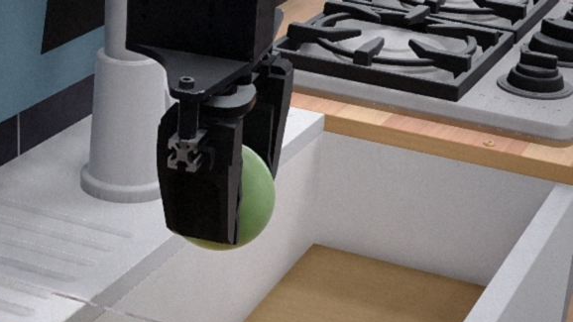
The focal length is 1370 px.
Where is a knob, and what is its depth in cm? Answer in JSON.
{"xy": [541, 74], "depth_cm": 86.4}
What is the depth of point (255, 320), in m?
0.797
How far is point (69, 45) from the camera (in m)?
0.710
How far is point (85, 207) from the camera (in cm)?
70.0
